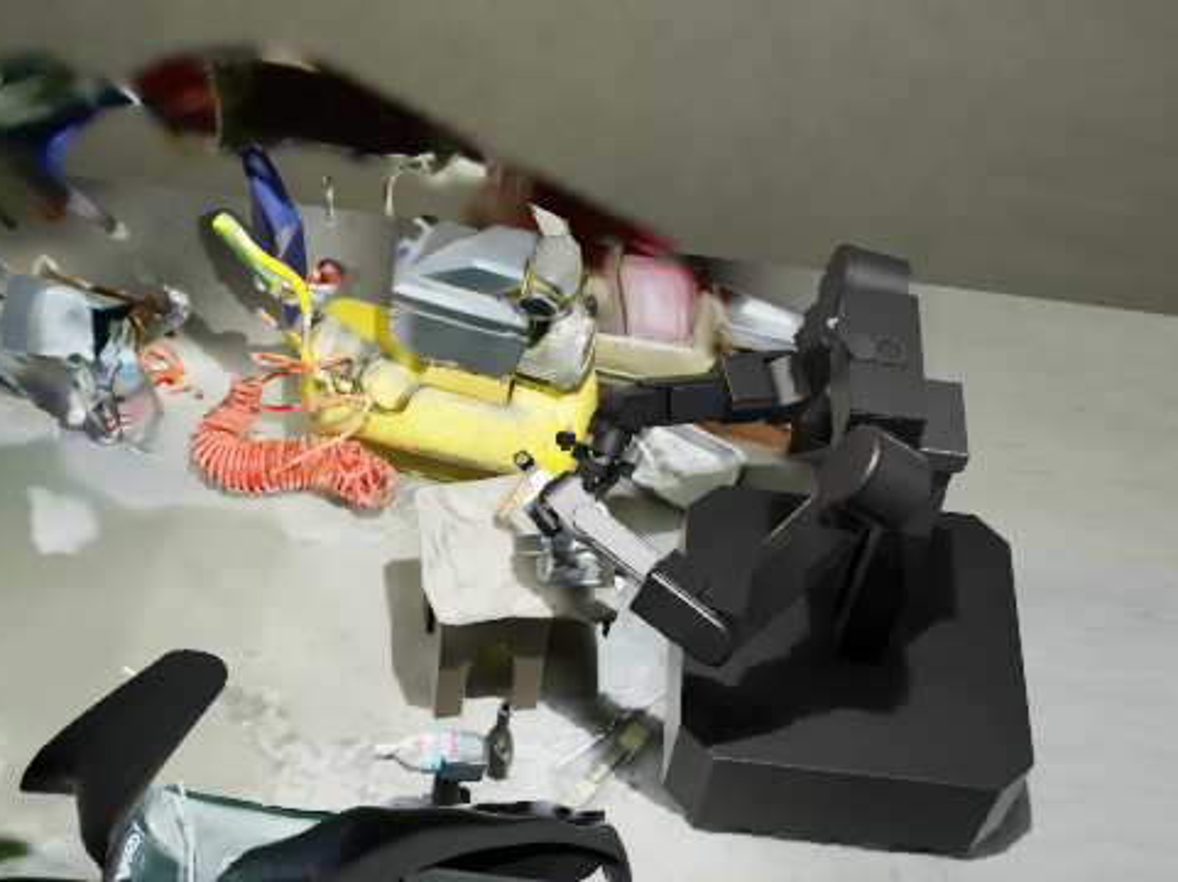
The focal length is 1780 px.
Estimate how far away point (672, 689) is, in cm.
316.7
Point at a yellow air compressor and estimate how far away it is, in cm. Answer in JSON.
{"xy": [515, 339], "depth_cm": 316.8}
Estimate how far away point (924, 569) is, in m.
3.24
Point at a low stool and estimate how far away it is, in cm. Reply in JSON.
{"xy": [446, 687], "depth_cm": 314.5}
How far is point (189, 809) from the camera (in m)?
2.70
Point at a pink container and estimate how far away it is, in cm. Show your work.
Pixel: (662, 309)
Endpoints: (617, 290), (692, 299)
Apparent size = sqrt((692 - 617)^2 + (299 - 290)^2) = 76 px
Physical size ≈ 15.7 cm
Depth = focal length * physical size / apparent size = 1780 * 15.7 / 76 = 367.7 cm
